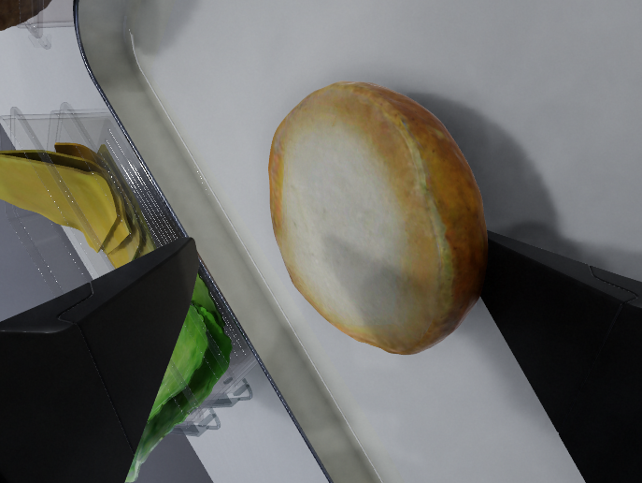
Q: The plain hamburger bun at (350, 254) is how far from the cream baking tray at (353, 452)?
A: 162 millimeters
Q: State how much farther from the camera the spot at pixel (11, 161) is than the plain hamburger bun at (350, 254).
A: 76 millimeters
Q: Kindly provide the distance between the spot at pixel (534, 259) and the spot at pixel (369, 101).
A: 58 millimeters
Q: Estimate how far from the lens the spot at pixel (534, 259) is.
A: 85 millimeters
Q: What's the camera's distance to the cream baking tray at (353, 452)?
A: 221 millimeters
